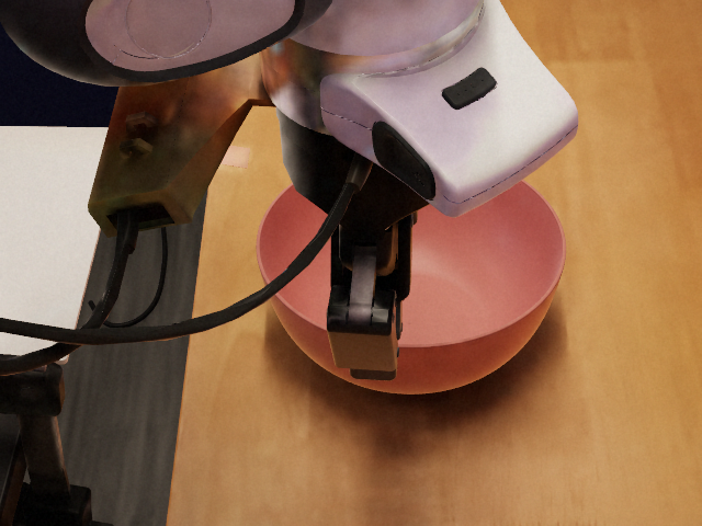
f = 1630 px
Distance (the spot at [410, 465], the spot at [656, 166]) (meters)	0.306
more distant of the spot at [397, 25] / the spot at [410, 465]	spot at [410, 465]
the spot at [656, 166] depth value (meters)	1.054
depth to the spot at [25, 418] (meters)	0.784
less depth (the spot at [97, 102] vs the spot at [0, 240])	spot at [0, 240]
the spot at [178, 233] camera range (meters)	2.165
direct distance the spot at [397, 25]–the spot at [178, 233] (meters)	1.612
